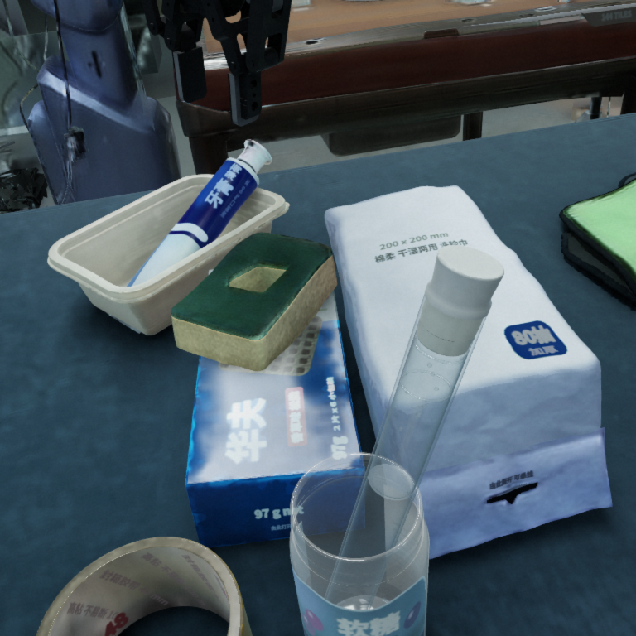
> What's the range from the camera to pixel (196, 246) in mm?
552 mm
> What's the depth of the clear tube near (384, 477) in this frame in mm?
232 mm
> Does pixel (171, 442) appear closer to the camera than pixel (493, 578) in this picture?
No
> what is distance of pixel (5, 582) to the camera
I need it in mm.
359 mm
